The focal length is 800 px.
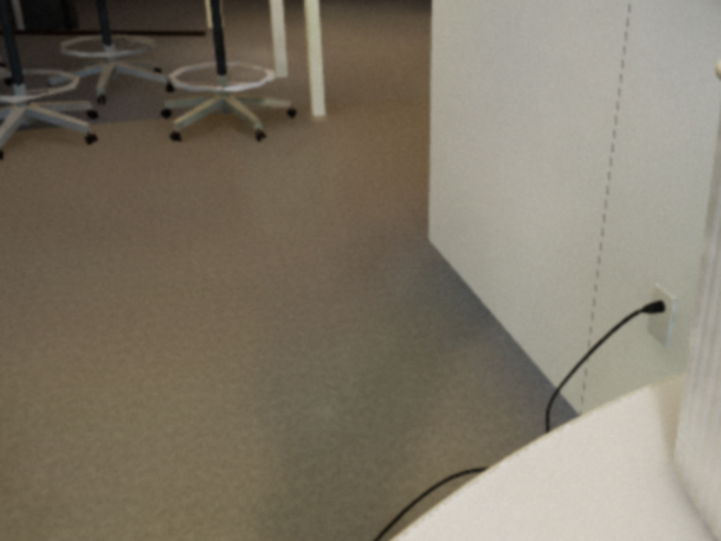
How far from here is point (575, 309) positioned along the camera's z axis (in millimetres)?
1954

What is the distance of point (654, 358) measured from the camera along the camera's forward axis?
1651mm

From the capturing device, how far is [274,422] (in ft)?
6.79

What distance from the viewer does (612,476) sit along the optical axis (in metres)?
0.30

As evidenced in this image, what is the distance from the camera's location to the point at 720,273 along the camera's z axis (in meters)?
0.24

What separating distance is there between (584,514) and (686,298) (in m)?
1.35

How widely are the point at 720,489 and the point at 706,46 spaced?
4.159ft

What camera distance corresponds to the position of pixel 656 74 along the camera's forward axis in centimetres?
148.3

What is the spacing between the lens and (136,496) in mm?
1870

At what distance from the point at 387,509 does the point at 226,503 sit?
356 mm

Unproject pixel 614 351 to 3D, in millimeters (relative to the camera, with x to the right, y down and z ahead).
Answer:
(592, 191, 1807)

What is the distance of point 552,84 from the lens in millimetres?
1884

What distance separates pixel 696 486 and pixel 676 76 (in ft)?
4.32

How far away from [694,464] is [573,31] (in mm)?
1635

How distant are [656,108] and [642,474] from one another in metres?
1.35

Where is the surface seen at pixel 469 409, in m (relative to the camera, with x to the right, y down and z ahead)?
(0.288, 0.362, 2.078)

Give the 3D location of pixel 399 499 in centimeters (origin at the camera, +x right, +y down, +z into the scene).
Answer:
(9.1, 51.2, 181.0)

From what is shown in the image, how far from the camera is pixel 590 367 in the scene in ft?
6.32
